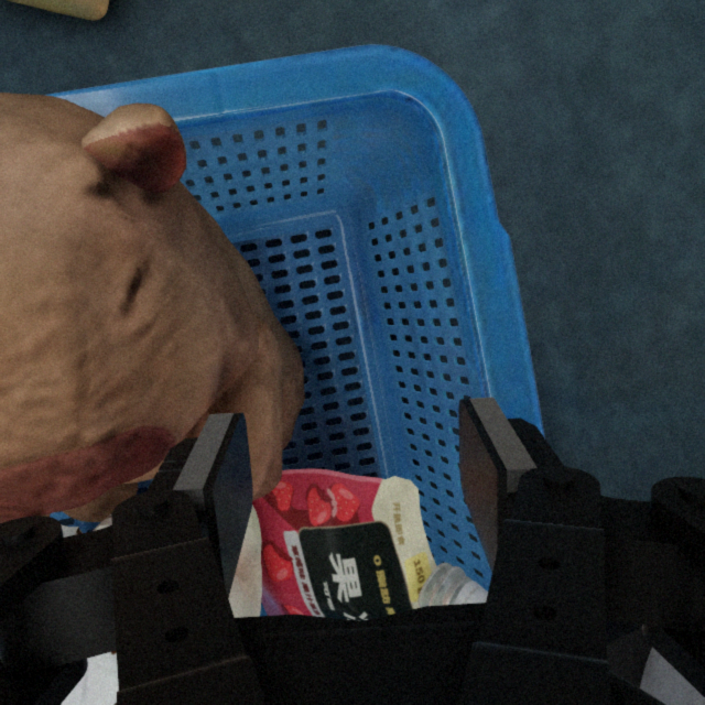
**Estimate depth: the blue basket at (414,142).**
Roughly 10.4 in.

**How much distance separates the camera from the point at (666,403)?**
About 14.9 in from the camera.

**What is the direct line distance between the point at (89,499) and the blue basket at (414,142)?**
6.5 in

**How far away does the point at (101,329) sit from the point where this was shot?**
Approximately 6.7 in.

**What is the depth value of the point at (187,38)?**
13.4 in or so.

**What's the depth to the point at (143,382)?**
7.3 in or so.

